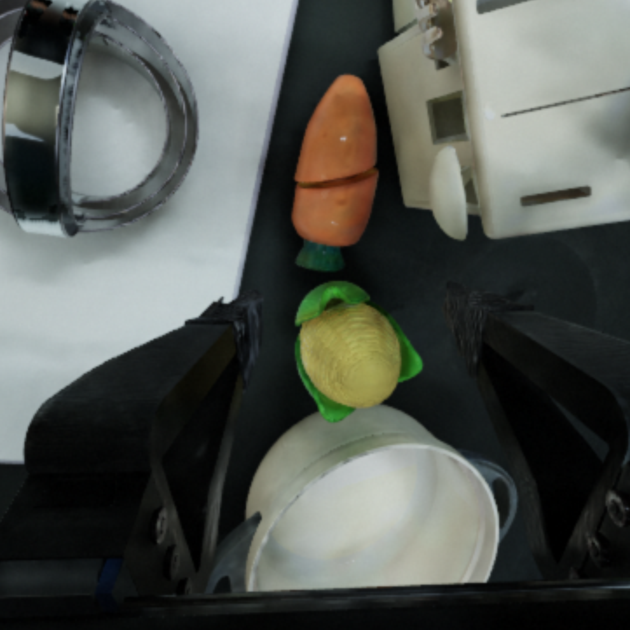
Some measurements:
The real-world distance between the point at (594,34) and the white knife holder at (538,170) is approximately 3.3cm.
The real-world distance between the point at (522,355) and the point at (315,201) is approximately 11.1cm.
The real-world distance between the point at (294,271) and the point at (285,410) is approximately 7.3cm.
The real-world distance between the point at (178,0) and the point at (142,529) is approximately 18.7cm.
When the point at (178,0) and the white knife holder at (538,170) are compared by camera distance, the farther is the point at (178,0).
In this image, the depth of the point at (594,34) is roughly 10.2cm.
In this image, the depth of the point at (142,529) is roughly 7.3cm.
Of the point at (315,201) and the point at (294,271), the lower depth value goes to the point at (315,201).
